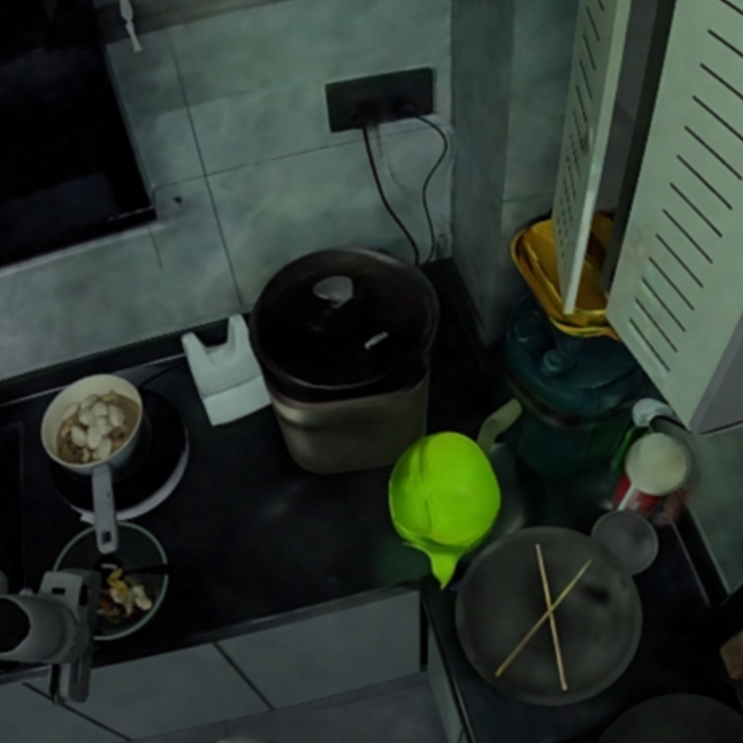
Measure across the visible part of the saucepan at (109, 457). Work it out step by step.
Physical size ≈ 15.7 cm
Opposite edges: (72, 477), (151, 435)
Apparent size = √((151 - 72)² + (477 - 435)²) = 89 px
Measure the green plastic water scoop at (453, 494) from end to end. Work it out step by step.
Physical size ≈ 18.9 cm
Opposite edges: (402, 537), (490, 464)
Apparent size = √((490 - 402)² + (537 - 464)²) = 114 px
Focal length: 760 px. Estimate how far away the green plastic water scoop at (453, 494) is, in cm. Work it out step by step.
Distance = focal length × physical size / apparent size = 760 × 18.9 / 114 = 126.0 cm
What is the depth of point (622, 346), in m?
1.091
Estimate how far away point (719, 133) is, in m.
0.590
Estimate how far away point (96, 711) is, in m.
1.468
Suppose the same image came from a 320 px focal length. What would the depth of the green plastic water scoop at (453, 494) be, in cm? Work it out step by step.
Distance = focal length × physical size / apparent size = 320 × 18.9 / 114 = 53.1 cm
